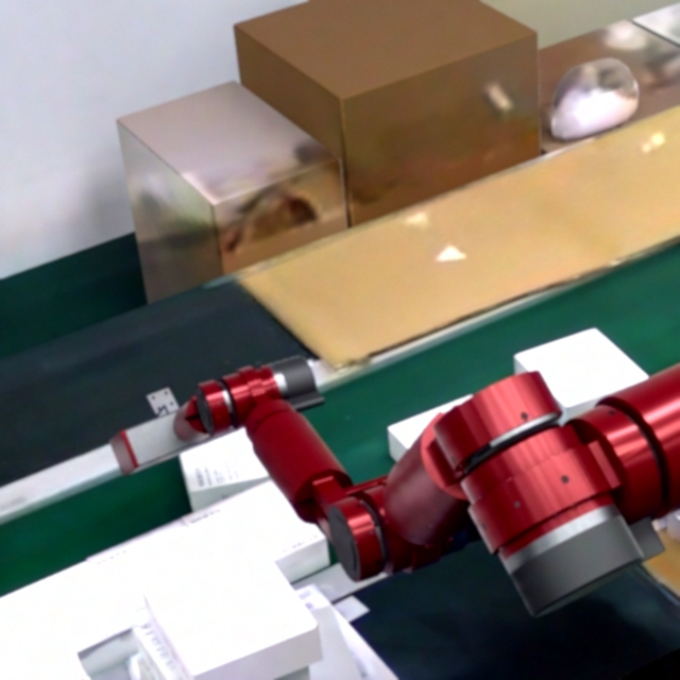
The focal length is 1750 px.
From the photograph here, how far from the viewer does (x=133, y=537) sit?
208.7 cm

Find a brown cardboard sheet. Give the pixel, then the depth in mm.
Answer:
[580,213], 2601 mm

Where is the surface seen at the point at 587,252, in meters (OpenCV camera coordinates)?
(0.353, -0.125, 2.502)

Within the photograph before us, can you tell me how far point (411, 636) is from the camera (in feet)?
6.269

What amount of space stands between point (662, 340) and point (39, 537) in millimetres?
856

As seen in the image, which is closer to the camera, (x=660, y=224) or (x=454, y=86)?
(x=660, y=224)

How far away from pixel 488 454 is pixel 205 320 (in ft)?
3.851

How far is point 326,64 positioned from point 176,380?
3.401ft

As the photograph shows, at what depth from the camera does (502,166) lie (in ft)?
10.986

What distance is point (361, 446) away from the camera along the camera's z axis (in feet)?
7.200

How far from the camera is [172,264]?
336.3cm

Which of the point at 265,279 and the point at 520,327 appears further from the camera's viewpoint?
the point at 265,279

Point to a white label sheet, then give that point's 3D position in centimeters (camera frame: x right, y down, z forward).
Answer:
[360,663], at (2.2, 34.7, 187.6)

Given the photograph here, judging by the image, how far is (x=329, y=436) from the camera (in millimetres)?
2219

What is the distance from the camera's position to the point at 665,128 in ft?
9.228

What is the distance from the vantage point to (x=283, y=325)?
96.17 inches

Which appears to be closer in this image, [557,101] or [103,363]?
[103,363]

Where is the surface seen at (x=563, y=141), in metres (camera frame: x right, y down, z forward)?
(0.436, -0.387, 3.412)

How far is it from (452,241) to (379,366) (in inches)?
12.54
